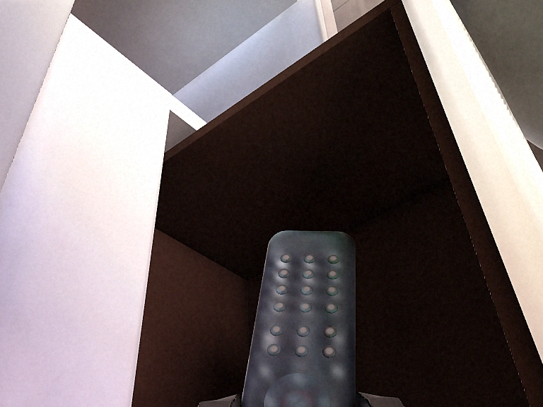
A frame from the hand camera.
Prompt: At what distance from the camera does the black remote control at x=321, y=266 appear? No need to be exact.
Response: It's roughly 0.26 meters from the lens.

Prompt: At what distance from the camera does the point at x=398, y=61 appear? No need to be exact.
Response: It's roughly 0.31 meters from the lens.

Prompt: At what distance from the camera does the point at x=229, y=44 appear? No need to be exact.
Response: It's roughly 0.79 meters from the lens.

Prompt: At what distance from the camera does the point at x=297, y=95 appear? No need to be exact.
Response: It's roughly 0.33 meters from the lens.

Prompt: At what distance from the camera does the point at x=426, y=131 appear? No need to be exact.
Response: It's roughly 0.35 meters from the lens.

